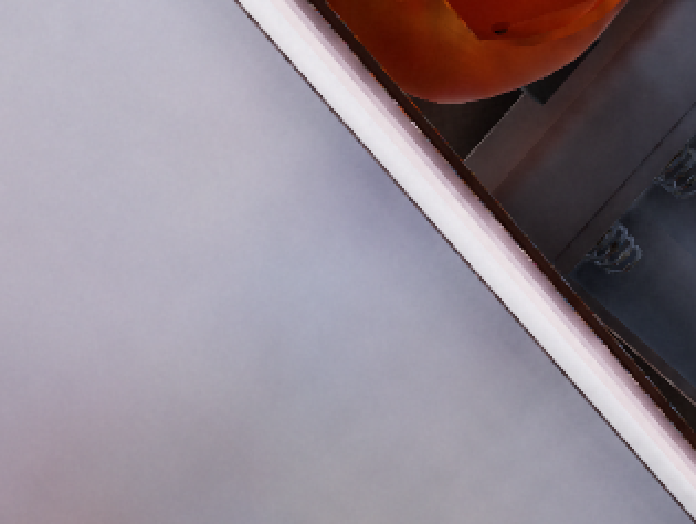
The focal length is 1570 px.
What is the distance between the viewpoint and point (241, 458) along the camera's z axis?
0.766 feet

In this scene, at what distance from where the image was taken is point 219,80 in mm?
215

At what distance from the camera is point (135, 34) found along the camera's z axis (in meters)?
0.210

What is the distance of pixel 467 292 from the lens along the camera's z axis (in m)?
0.235

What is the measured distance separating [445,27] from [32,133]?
0.061 m

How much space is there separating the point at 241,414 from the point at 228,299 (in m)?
0.018

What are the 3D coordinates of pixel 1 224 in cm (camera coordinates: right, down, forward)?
(-4.7, -0.5, 21.3)

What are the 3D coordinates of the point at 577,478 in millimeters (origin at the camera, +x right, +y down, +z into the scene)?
(35, 34, 250)

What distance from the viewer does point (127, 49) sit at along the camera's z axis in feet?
0.689

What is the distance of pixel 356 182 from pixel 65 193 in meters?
0.042

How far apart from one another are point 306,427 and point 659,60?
73mm

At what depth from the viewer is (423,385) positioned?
0.238 m

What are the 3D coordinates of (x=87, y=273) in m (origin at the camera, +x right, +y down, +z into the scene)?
(-0.036, 0.002, 0.218)

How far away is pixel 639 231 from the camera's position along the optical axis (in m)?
0.238

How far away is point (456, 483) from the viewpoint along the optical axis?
0.244 metres

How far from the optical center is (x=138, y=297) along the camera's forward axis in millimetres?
221
